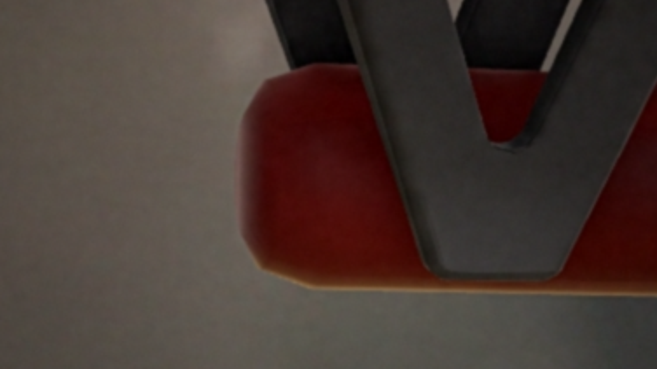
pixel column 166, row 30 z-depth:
95 cm.
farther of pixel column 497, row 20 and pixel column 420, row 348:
Pixel column 420, row 348.
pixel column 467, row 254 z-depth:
40 cm.
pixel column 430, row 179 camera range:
39 cm.
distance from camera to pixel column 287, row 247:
40 cm.
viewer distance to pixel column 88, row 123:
95 cm.
